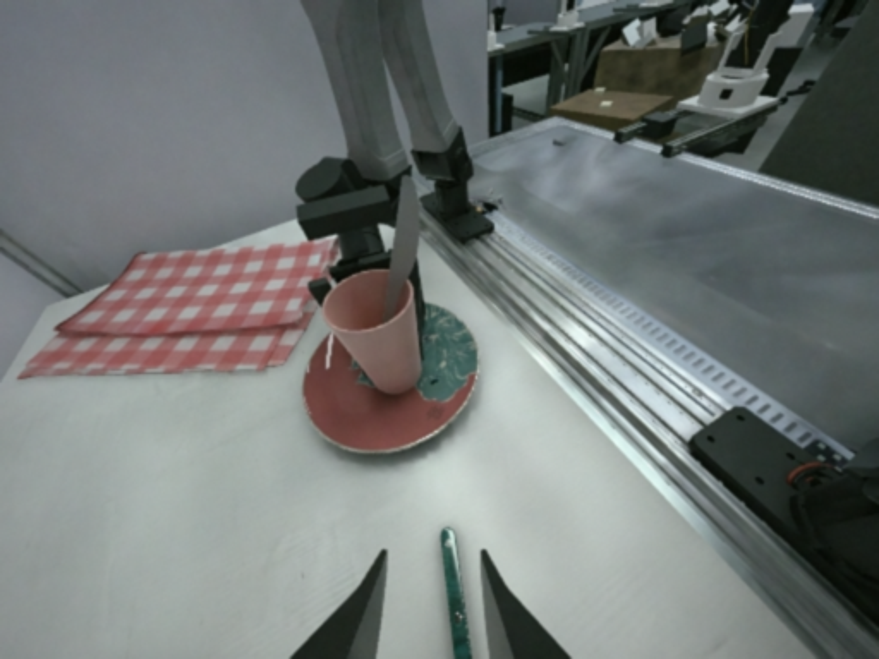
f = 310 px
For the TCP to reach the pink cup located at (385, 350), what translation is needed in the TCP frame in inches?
1.9 to the left / 4.5 up / 4.7 forward
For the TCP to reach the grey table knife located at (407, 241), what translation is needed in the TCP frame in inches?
1.0 to the left / 8.2 up / 3.5 forward
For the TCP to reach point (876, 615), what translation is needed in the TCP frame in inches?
11.7 to the right / 2.7 down / 2.4 forward
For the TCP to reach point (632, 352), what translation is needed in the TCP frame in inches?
9.2 to the right / 4.6 up / 7.8 forward
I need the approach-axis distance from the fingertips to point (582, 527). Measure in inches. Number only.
4.5
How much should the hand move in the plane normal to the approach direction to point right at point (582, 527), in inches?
4.9 to the right / 1.5 down
